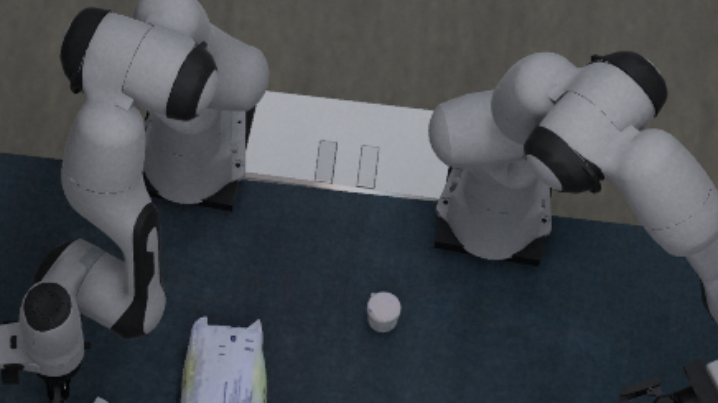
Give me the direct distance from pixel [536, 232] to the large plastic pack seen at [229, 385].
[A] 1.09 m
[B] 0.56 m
[B]
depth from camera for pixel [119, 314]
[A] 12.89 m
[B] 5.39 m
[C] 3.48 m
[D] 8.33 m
[C]
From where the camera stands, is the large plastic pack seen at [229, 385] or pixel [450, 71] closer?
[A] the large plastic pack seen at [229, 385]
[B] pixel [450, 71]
[A]
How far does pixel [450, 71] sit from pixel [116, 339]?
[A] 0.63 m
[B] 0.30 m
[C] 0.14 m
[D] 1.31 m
[D]
